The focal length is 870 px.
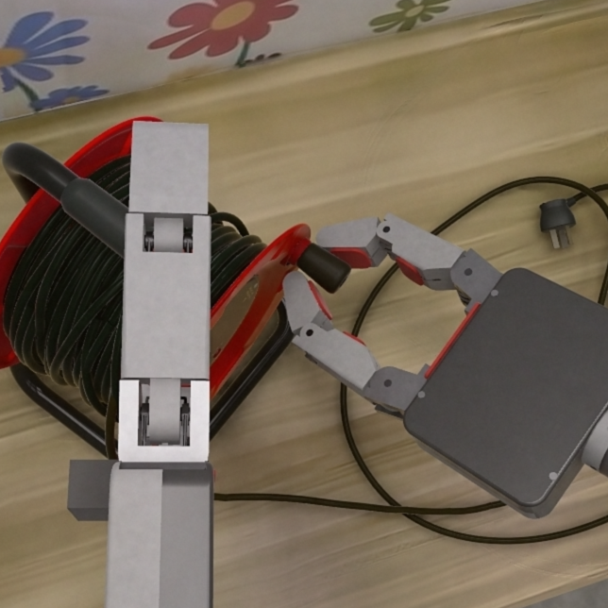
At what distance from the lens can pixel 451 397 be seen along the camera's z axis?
596mm

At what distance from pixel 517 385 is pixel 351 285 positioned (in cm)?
32.3

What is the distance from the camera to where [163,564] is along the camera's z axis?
326mm

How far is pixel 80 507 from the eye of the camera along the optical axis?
38.1 cm

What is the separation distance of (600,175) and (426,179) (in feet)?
0.629

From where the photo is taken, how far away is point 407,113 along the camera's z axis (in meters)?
0.930

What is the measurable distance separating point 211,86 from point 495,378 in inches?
18.80

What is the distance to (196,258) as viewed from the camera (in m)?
0.376

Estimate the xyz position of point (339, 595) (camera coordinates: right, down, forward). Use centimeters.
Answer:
(3.4, 27.9, 81.6)

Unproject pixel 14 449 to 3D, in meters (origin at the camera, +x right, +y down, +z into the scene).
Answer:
(-0.273, 0.138, 0.809)

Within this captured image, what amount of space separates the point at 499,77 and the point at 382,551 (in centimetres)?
51.5

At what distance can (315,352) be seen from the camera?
0.651 meters

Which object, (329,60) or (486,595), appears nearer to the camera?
(486,595)

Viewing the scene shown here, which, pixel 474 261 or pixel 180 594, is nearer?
pixel 180 594

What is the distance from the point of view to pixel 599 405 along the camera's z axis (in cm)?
55.9

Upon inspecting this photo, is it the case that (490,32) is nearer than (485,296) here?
No

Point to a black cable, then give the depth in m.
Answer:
(559, 211), 0.897 m

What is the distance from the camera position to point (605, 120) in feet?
3.139
